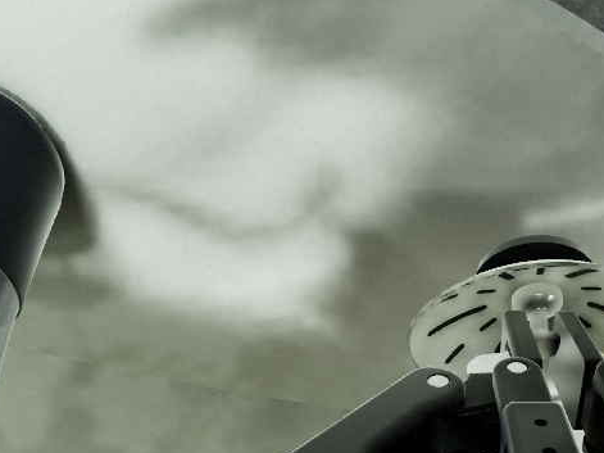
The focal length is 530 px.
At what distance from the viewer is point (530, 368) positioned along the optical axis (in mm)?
110

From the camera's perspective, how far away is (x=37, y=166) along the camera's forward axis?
162 mm

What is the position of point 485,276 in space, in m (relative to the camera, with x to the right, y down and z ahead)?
(0.045, 0.012, 0.126)

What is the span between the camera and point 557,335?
14.2cm

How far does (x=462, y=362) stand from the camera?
0.18 m

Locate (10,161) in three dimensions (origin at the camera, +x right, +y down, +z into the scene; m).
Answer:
(-0.091, -0.023, 0.151)

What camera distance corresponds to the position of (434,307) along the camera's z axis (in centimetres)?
15.1

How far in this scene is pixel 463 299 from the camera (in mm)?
156

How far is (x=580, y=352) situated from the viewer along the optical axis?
120 mm

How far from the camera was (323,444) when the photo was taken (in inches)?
3.66

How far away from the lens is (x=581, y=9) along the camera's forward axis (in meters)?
0.57

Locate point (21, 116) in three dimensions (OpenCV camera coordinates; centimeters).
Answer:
(-9.3, -3.8, 15.7)
